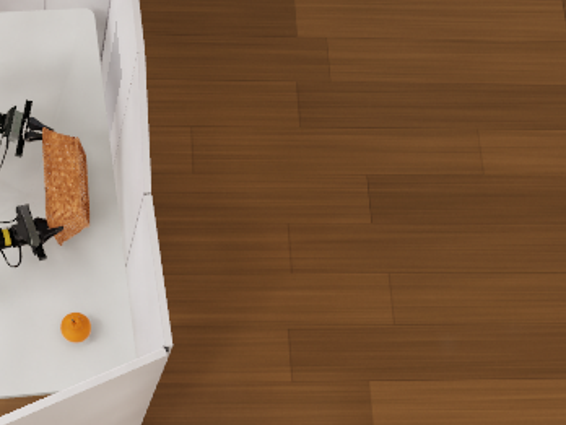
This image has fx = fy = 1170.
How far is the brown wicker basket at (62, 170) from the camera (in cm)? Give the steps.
Real size ≈ 28.5 cm
Opposite edges: (63, 135), (69, 239)
Apparent size = sqrt((69 - 63)^2 + (239 - 135)^2) = 104 px
Distance from the camera = focal length * real size / apparent size = 1170 * 28.5 / 104 = 320.6 cm
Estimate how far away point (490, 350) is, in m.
4.106
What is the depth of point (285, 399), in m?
3.973
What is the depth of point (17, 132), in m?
3.161
